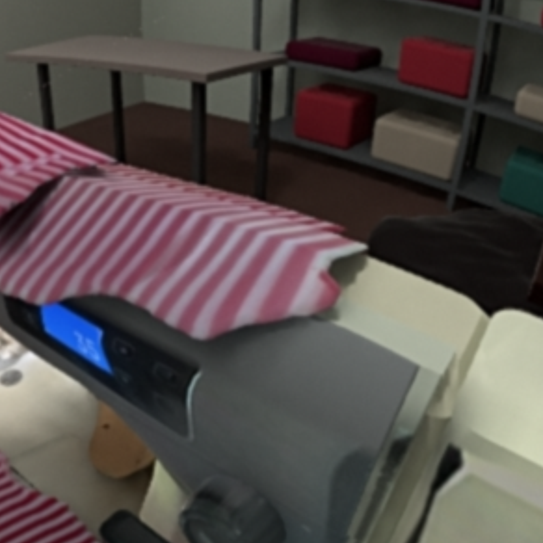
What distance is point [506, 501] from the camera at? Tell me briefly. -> The depth is 7.7 inches.
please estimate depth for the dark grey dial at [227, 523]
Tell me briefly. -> Estimated at 9.8 inches.
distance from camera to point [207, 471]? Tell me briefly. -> 11.2 inches from the camera.
